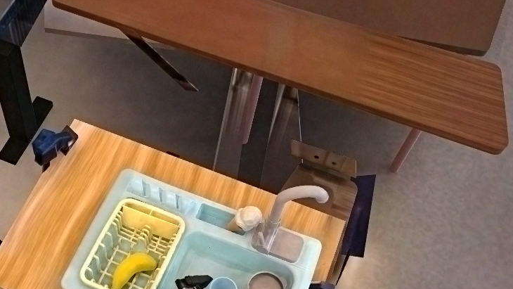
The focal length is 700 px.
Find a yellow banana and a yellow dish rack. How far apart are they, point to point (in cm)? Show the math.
Yellow banana: pixel (145, 260), depth ≈ 124.9 cm
Yellow dish rack: pixel (152, 223), depth ≈ 127.9 cm
Gap across the image ≈ 6.5 cm
Depth gap = 127.9 − 124.9 = 3.0 cm
Distance = √(gap across the image² + depth gap²) = √(6.5² + 3.0²) = 7.2 cm
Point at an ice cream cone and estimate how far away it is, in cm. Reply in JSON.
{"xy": [251, 219], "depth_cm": 122.7}
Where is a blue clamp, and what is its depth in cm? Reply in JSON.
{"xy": [53, 144], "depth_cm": 136.5}
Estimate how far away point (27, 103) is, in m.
2.137
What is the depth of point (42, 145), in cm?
135.9
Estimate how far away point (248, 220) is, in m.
1.229
